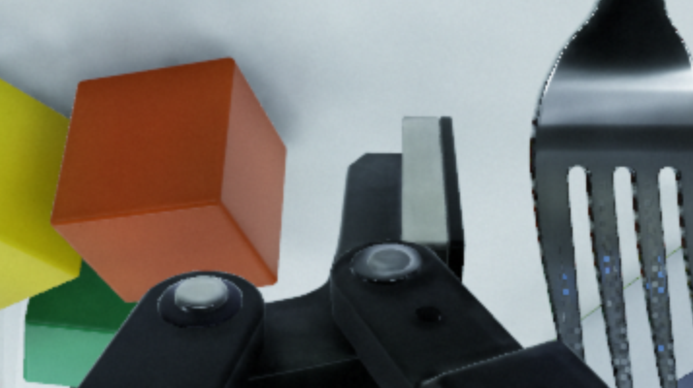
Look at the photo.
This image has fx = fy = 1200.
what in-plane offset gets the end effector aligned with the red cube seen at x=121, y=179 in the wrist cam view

110 mm left, 72 mm down

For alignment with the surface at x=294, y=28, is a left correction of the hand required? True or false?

True

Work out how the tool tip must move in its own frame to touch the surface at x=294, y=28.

64 mm left, 37 mm down, 164 mm forward

